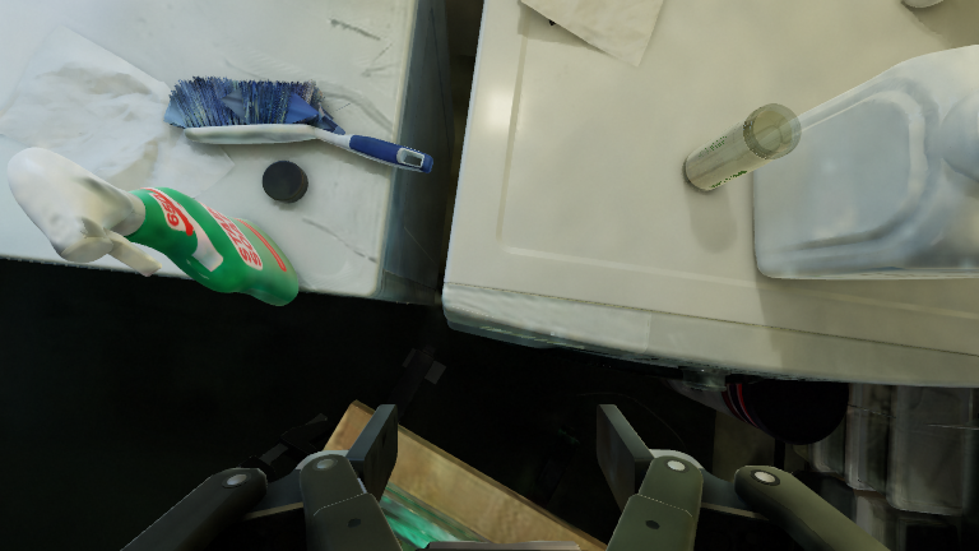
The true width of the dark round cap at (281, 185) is 53 mm.
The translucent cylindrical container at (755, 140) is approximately 45 mm in width.
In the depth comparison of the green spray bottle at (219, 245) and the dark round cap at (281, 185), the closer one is the green spray bottle.
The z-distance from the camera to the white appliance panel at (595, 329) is 413 mm.
